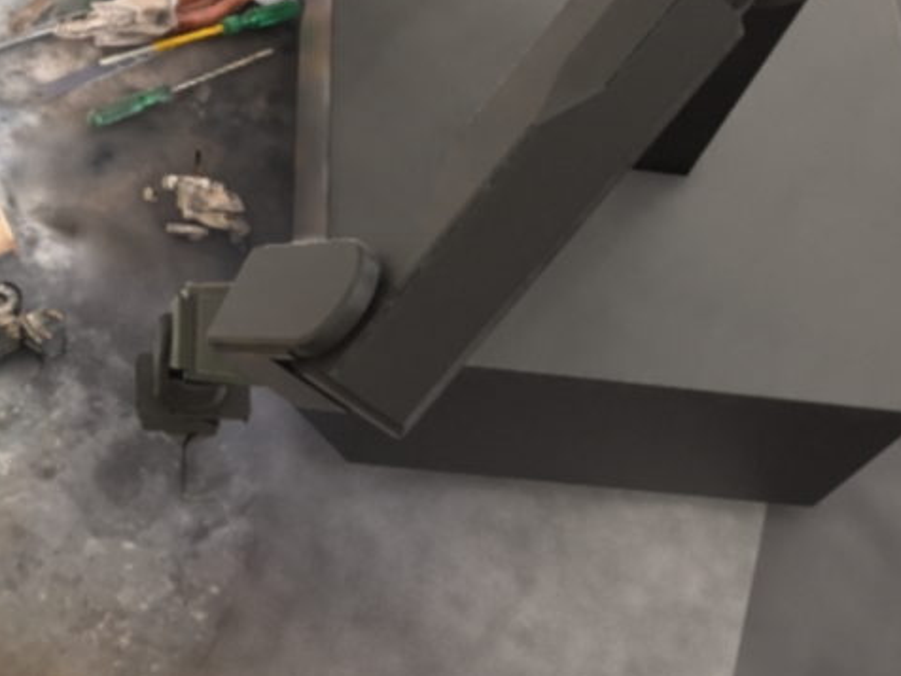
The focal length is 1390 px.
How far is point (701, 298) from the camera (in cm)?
124.4
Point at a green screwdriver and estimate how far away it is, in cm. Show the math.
Position in the image: (224, 25)
Edge pixels: (100, 62), (298, 5)
Size in the image = √((298 − 100)² + (62 − 5)²) = 206 px
Real size ≈ 24.6 cm
Depth = focal length × real size / size in the image = 1390 × 24.6 / 206 = 166.0 cm
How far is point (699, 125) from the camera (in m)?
1.240
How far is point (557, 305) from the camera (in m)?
1.212
